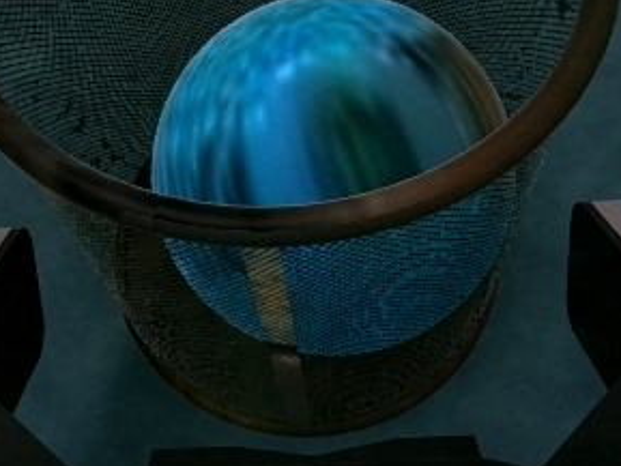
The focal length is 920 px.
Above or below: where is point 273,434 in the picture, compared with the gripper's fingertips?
Point 273,434 appears below the gripper's fingertips in the picture.
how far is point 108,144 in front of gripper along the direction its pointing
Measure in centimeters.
Point 108,144: 4.0 cm.
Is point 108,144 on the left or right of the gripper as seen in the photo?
Left.
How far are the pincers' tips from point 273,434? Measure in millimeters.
48 mm from the fingertips.
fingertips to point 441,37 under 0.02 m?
No.
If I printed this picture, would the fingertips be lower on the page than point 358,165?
Yes.
